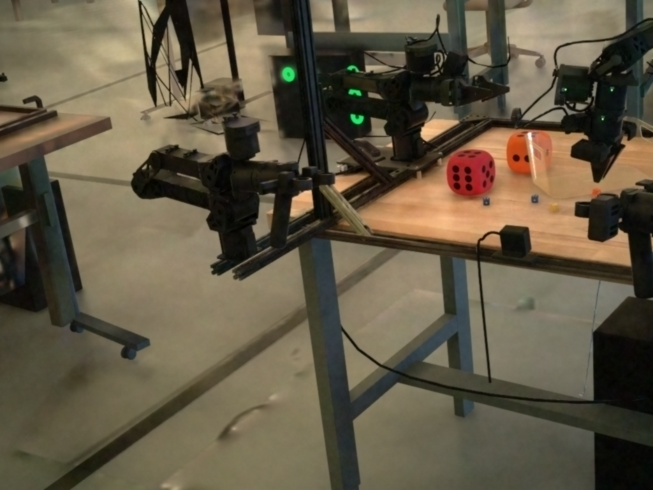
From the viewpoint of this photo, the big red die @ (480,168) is 2.18 m away.
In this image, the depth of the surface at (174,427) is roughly 3.10 m.
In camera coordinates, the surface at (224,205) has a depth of 1.88 m.
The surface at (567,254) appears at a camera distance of 1.88 m.
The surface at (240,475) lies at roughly 2.83 m from the camera.
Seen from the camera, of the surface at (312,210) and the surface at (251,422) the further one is the surface at (251,422).
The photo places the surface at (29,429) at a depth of 3.19 m.
